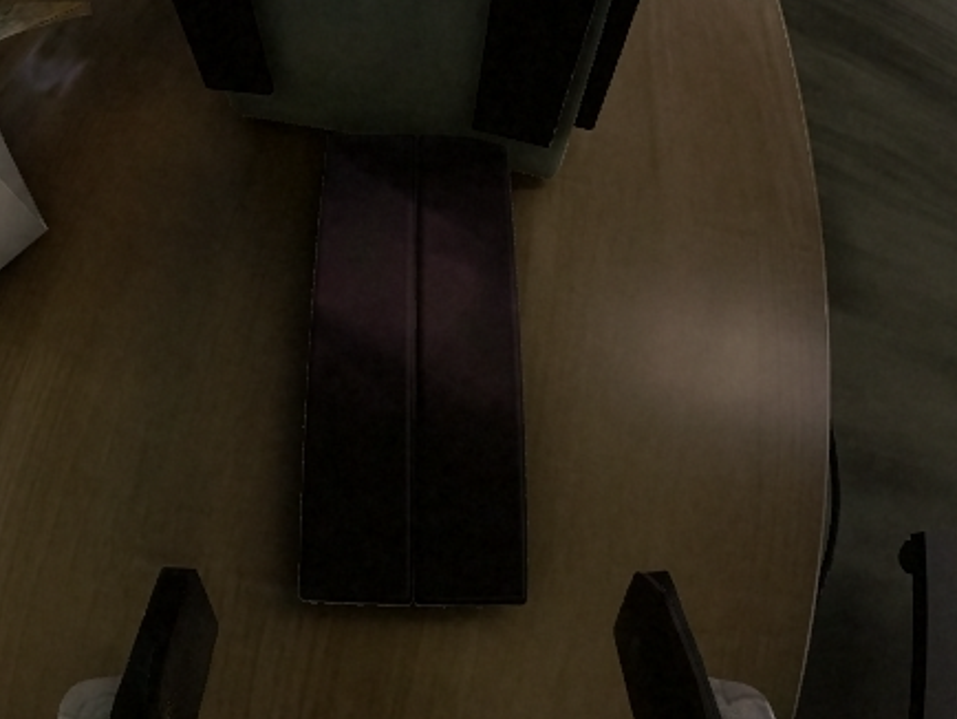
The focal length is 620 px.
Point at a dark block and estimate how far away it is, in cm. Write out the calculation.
Pixel: (446, 272)
Endpoints: (307, 370), (522, 370)
Span in the image = 522 − 307 = 215 px
Physical span ≈ 6.4 cm
Depth = focal length × physical span / span in the image = 620 × 6.4 / 215 = 18.5 cm
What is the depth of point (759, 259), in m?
0.21
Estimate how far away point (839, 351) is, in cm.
84.7
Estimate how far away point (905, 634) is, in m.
0.72
